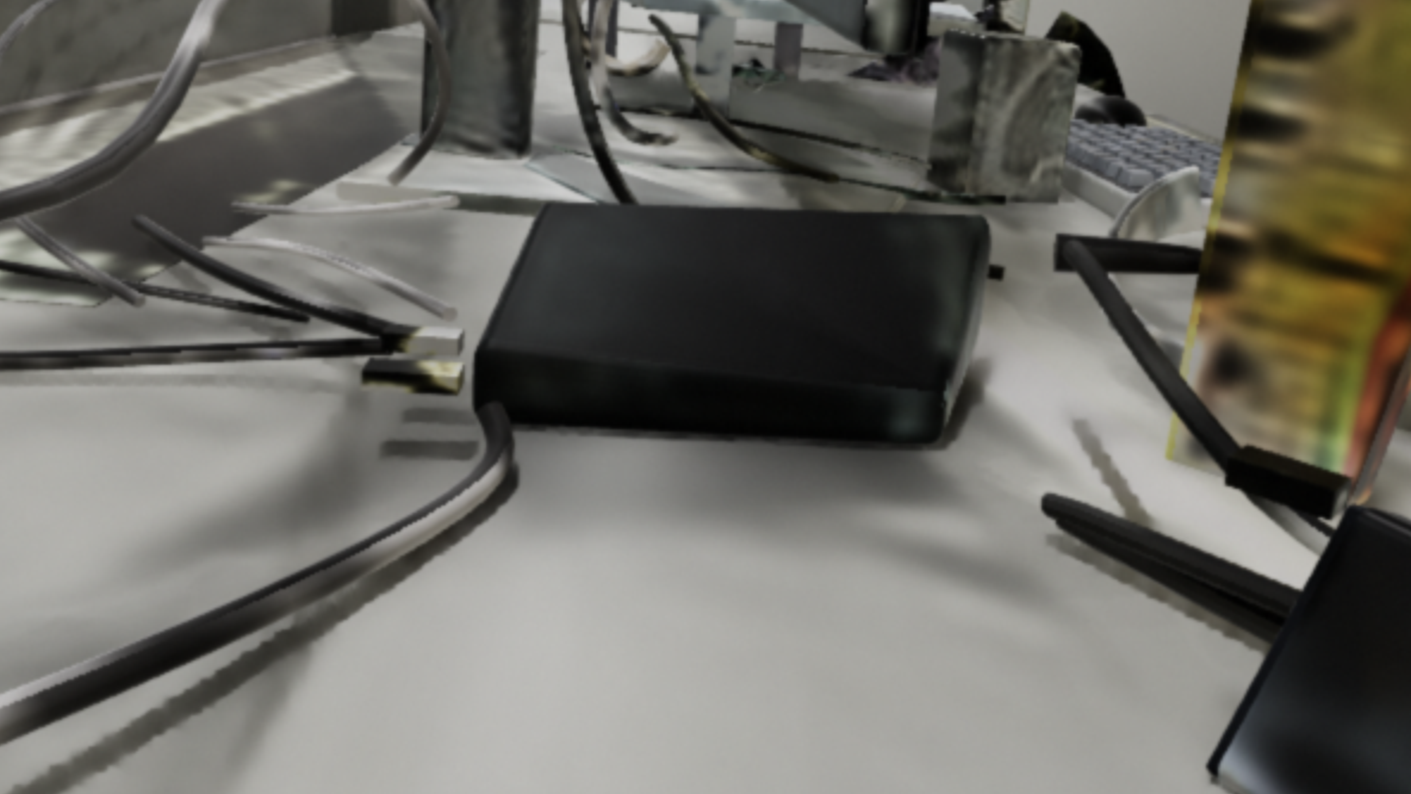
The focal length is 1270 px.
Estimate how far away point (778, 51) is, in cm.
116.4
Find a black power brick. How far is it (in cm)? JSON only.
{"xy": [899, 315], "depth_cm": 34.6}
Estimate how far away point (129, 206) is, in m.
0.47
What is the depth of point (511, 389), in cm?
30.6
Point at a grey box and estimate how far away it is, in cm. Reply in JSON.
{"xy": [1016, 127], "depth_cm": 68.5}
